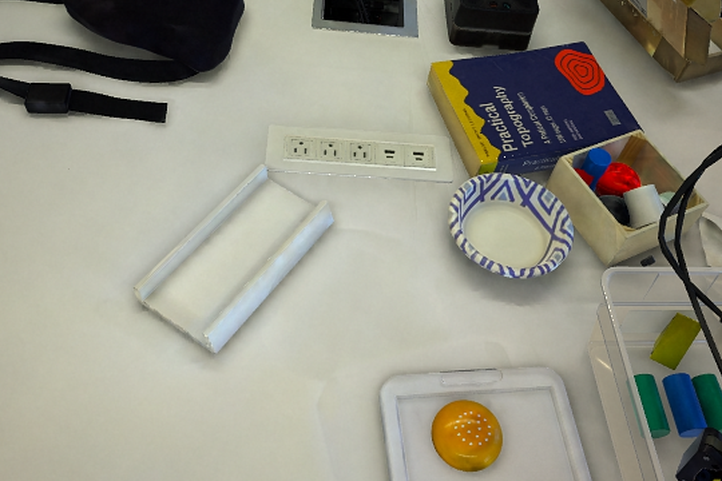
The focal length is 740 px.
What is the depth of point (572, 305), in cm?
85.2
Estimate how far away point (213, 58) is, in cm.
98.7
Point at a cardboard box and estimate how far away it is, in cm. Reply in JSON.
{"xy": [662, 7], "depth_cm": 104.5}
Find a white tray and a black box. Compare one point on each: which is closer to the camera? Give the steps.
White tray: at (239, 250), depth ~ 83.5 cm
Black box: at (502, 15), depth ~ 106.1 cm
Depths: 83.5 < 106.1
Closer to the camera: white tray
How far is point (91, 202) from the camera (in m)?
0.860
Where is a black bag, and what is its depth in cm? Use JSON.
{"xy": [205, 22], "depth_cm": 99.4}
